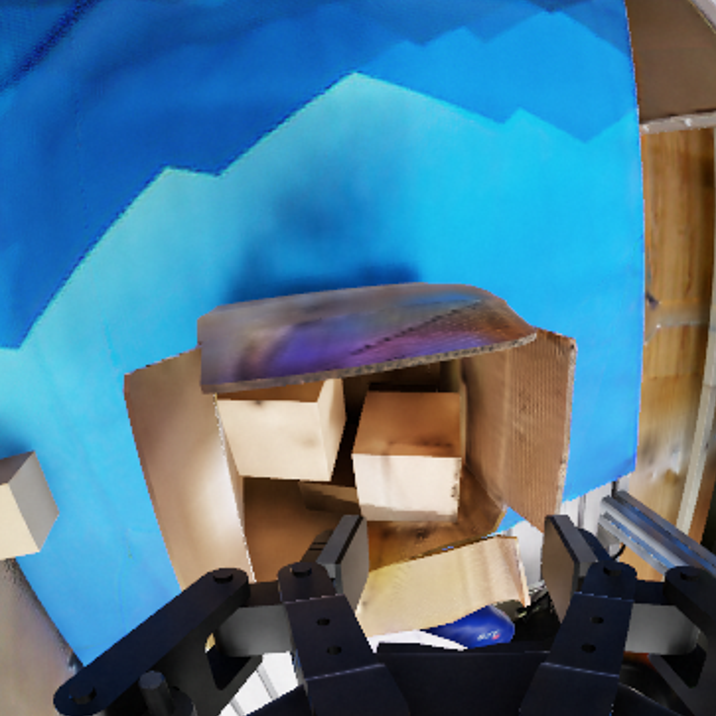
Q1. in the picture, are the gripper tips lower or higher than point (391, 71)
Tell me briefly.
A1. In the picture, the gripper tips appear lower than point (391, 71).

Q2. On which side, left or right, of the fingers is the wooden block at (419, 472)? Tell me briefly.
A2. Left!

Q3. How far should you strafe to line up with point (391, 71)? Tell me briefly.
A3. Maybe 3.7 centimetres to the left.

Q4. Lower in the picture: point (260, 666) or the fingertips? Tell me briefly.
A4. Point (260, 666) is lower in the picture.

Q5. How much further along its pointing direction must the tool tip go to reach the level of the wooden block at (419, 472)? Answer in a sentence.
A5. It's 7.0 centimetres.

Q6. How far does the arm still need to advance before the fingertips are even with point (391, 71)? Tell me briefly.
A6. 13.8 centimetres in the pointing direction.

